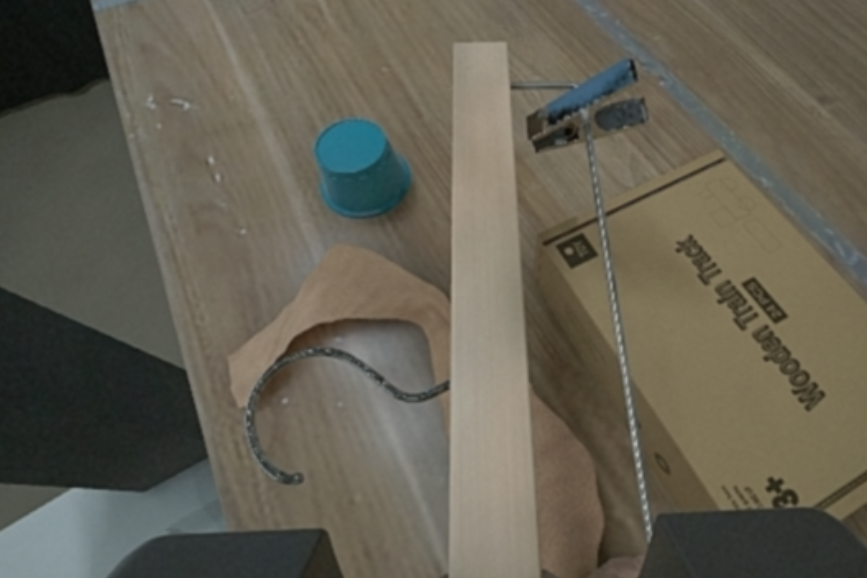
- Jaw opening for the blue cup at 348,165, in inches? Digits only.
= 2.8
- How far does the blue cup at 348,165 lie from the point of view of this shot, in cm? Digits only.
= 34.1
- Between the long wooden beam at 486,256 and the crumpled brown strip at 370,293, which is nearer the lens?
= long wooden beam
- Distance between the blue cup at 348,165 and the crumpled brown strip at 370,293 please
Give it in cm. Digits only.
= 10.0
